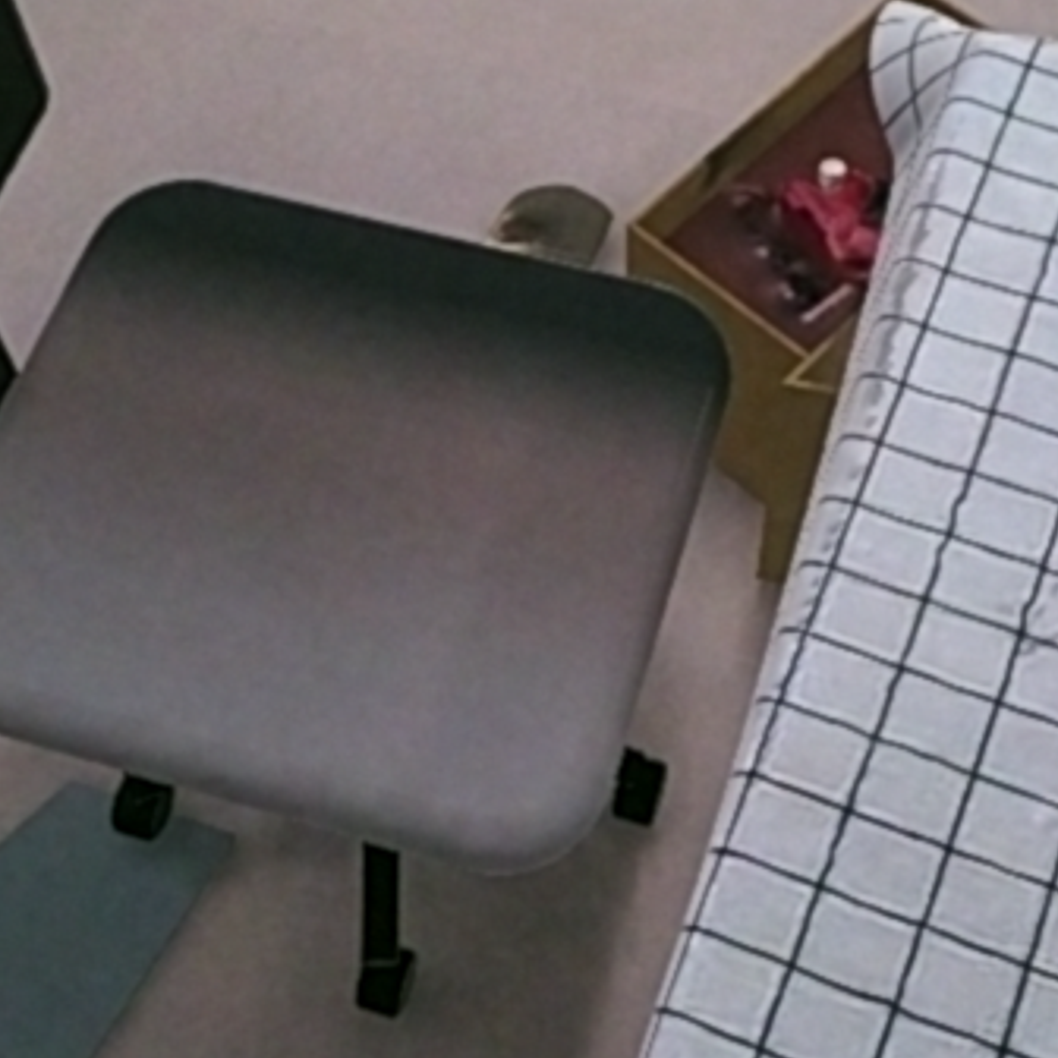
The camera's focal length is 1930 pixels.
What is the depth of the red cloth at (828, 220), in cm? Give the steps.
Real size ≈ 8.0 cm
Endpoints: (824, 186), (837, 283)
Apparent size = √((837 - 824)² + (283 - 186)²) = 98 px
Depth = focal length × real size / apparent size = 1930 × 8.0 / 98 = 157.6 cm
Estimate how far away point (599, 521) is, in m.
1.23
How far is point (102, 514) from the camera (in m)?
1.24
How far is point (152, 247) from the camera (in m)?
1.35
